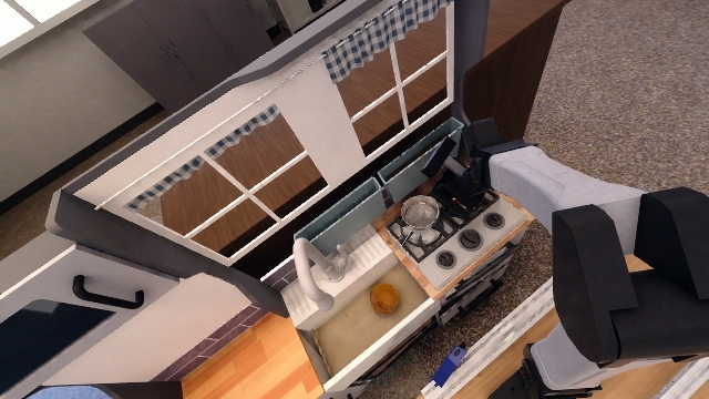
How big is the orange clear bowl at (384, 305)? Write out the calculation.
Physical size: about 7.9 cm
Edges: (370, 298), (398, 298)
Size in pixels = 398 - 370 = 28 px
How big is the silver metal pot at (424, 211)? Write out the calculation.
Physical size: about 9.8 cm
Edges: (401, 212), (438, 212)
Size in pixels = 438 - 401 = 37 px
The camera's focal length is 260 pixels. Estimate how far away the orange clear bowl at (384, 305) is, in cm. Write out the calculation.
Distance = focal length * physical size / size in pixels = 260 * 7.9 / 28 = 73.4 cm
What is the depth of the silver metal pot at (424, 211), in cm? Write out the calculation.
Distance = focal length * physical size / size in pixels = 260 * 9.8 / 37 = 68.9 cm
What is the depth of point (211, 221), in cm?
47.3
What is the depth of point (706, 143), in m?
1.102
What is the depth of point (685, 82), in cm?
127.4
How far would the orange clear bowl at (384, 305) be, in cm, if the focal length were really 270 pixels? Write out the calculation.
Distance = focal length * physical size / size in pixels = 270 * 7.9 / 28 = 76.2 cm
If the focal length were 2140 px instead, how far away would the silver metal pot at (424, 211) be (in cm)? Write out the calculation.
Distance = focal length * physical size / size in pixels = 2140 * 9.8 / 37 = 566.8 cm
